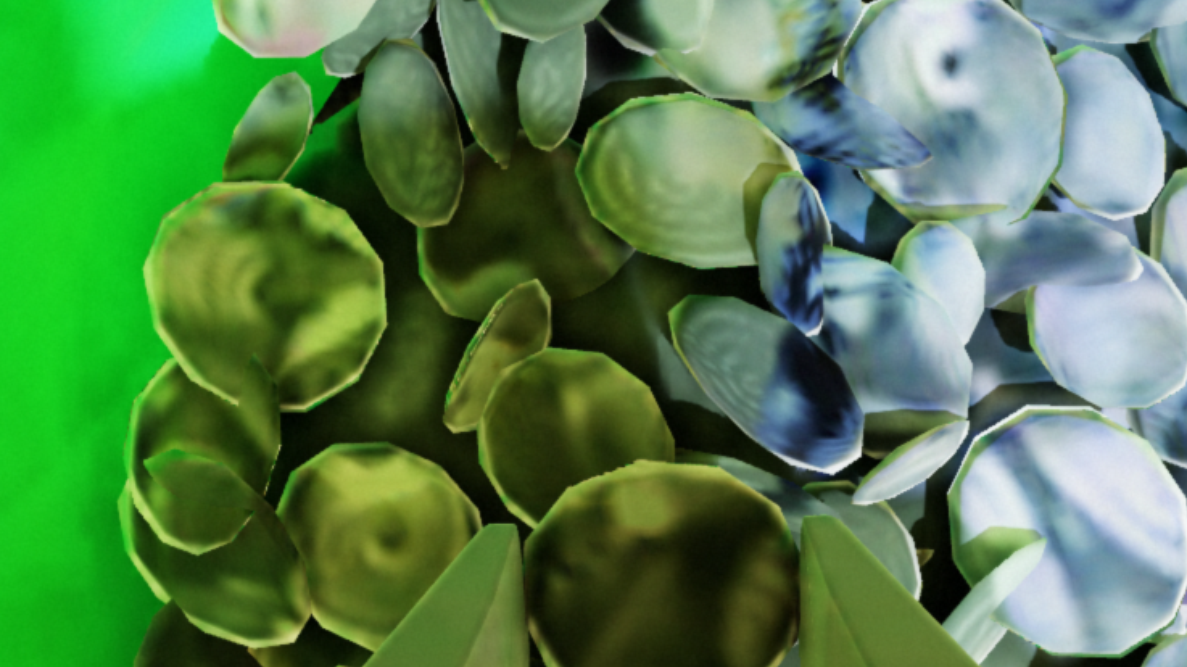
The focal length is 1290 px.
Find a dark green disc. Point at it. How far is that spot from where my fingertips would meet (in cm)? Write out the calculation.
Where the fingertips would meet: pixel (660, 571), depth ≈ 11.9 cm
Dark green disc: pixel (704, 604), depth ≈ 11.8 cm
Ahead = object depth - fingertip depth = 11.8 - 11.9 = -0.1 cm
Right of the fingertips ≈ 0.4 cm
Down from the fingertips ≈ 0.3 cm
Total distance = √(ahead² + right² + down²) = √((-0.1)² + 0.4² + 0.3²) = 0.5 cm
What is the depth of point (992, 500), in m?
0.149
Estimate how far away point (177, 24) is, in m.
0.155
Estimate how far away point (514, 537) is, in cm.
11.3
